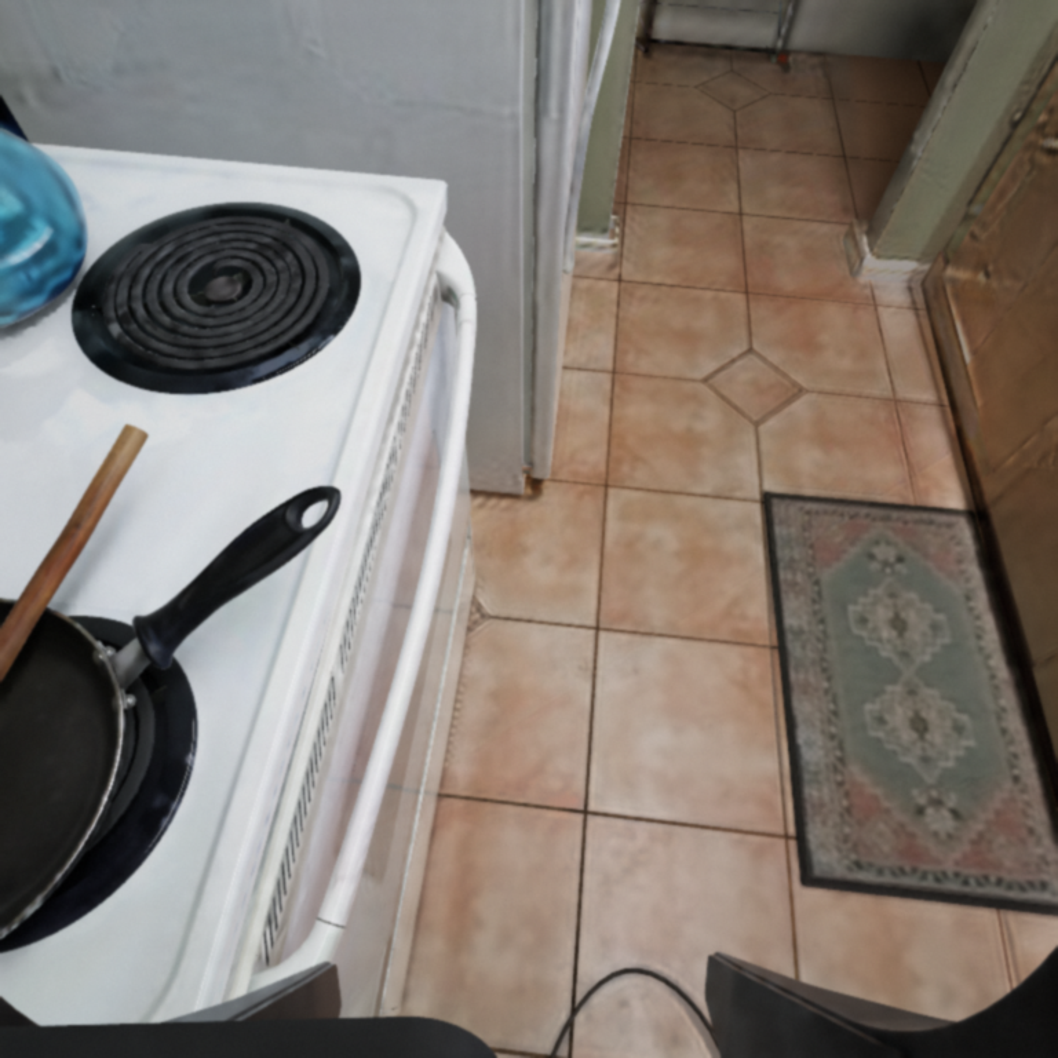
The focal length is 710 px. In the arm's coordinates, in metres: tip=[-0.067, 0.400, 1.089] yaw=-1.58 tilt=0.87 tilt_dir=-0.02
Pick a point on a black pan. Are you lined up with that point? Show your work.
Black pan: pixel (61, 776)
Spot straight below the gripper: (513, 961)
Offset right in the picture ≈ -0.257 m
Offset up in the picture ≈ 0.098 m
Picture right, in the arm's axes = (cos(yaw), sin(yaw)) = (cos(-1.58), sin(-1.58)) = (-0.009, -1.000)
Picture up, in the arm's axes = (-sin(yaw), cos(yaw)) = (1.000, -0.009)
Move = offset right × picture right + offset up × picture up = -0.257 × (-0.009, -1.000) + 0.098 × (1.000, -0.009) = (0.100, 0.256) m
Goal = tip + move = (-0.067, 0.400) + (0.100, 0.256) = (0.033, 0.656) m
Length of the move = √(0.100² + 0.256²) = 0.275 m
Lined up (within 0.02 m)? 0.275 ≥ 0.02, so no
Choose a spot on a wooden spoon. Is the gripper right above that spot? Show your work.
Wooden spoon: pixel (22, 627)
Spot straight below the gripper: (513, 961)
Offset right in the picture ≈ -0.281 m
Offset up in the picture ≈ 0.171 m
Picture right, in the arm's axes = (cos(yaw), sin(yaw)) = (cos(-1.58), sin(-1.58)) = (-0.009, -1.000)
Picture up, in the arm's axes = (-sin(yaw), cos(yaw)) = (1.000, -0.009)
Move = offset right × picture right + offset up × picture up = -0.281 × (-0.009, -1.000) + 0.171 × (1.000, -0.009) = (0.174, 0.279) m
Goal = tip + move = (-0.067, 0.400) + (0.174, 0.279) = (0.107, 0.679) m
Length of the move = √(0.174² + 0.279²) = 0.329 m
Lined up (within 0.02 m)? 0.329 ≥ 0.02, so no
